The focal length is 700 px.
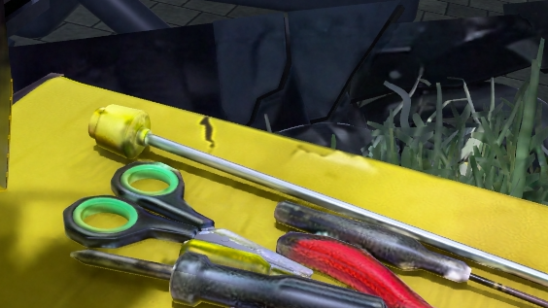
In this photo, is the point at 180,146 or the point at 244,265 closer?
the point at 244,265

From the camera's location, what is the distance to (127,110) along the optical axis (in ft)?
1.278

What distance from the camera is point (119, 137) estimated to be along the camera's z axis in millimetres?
382

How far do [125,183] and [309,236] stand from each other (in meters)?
0.102

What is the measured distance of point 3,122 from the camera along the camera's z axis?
18.9 cm

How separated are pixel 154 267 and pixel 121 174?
8.4 centimetres

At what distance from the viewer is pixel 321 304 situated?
28.6 centimetres

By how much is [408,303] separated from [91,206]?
0.161 meters

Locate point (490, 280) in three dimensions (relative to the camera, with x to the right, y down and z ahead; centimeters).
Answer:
(10.2, 5.9, 32.3)

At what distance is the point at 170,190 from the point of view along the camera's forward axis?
14.37 inches

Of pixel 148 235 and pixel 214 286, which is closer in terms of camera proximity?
pixel 214 286

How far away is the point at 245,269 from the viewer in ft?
1.021

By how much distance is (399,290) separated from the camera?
1.010 feet

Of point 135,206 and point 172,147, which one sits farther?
point 172,147

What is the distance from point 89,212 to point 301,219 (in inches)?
4.14

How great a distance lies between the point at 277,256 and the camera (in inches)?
13.03

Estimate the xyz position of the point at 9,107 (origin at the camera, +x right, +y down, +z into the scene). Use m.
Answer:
(-0.075, -0.013, 0.202)

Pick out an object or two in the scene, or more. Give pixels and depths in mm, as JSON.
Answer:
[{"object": "thin black screwdriver", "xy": [309, 221], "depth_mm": 345}, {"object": "scissors", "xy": [141, 226], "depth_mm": 338}]
